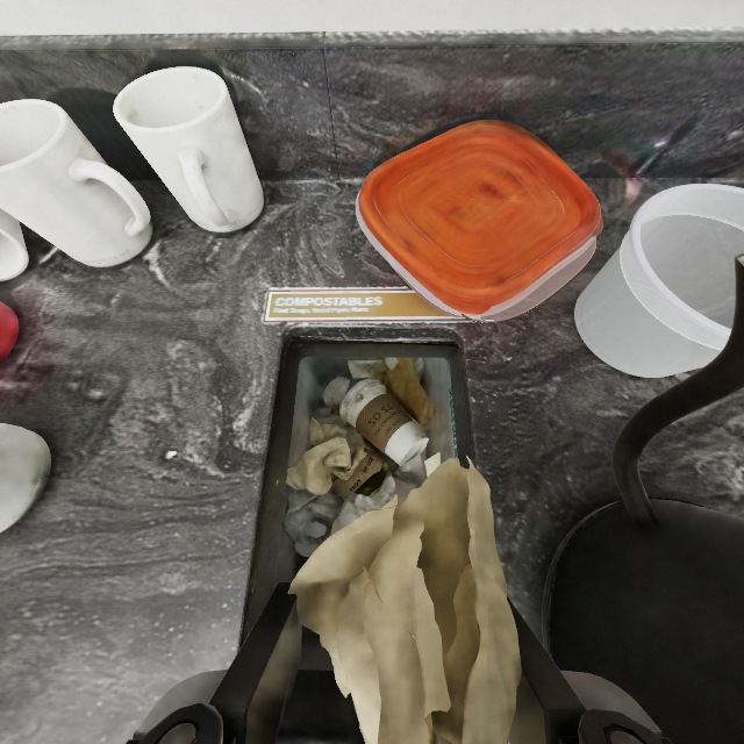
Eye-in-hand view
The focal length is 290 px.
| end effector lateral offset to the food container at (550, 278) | 11.9 centimeters to the right |
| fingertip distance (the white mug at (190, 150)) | 29.1 centimeters |
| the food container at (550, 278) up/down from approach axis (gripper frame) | 15.0 centimeters up |
